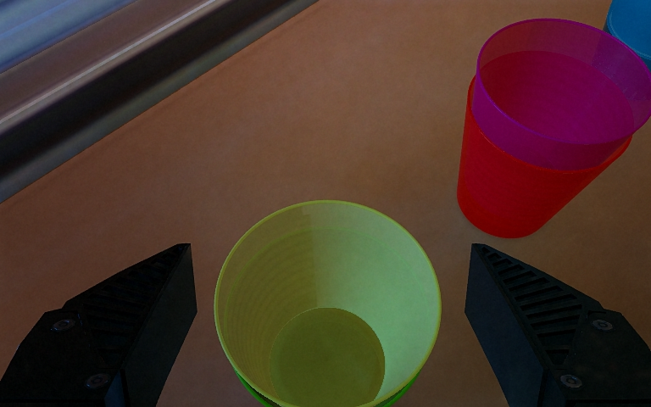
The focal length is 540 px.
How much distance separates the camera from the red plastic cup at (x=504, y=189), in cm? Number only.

26.2

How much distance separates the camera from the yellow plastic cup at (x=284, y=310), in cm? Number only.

25.2

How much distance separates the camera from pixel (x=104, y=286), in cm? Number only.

15.7

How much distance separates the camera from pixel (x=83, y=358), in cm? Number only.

12.7

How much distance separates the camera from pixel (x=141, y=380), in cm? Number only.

13.5

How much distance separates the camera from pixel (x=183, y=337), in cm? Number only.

17.5

